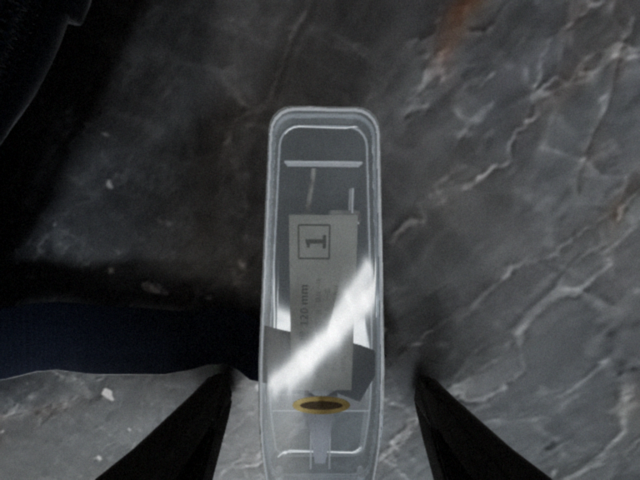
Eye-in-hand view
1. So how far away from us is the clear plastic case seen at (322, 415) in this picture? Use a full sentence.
The estimated depth of the clear plastic case seen at (322, 415) from the camera is 7.5cm.
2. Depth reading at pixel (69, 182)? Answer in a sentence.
The distance between the camera and pixel (69, 182) comes out to 7.8cm.
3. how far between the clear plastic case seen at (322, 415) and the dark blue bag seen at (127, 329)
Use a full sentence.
Measured point to point, the clear plastic case seen at (322, 415) and the dark blue bag seen at (127, 329) are 6.8cm apart.
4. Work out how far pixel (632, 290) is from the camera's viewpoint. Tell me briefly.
The camera is separated from pixel (632, 290) by 8.7cm.
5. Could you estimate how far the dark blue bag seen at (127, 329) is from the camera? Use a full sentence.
Relative to the camera, the dark blue bag seen at (127, 329) sits at a depth of 7.1cm.
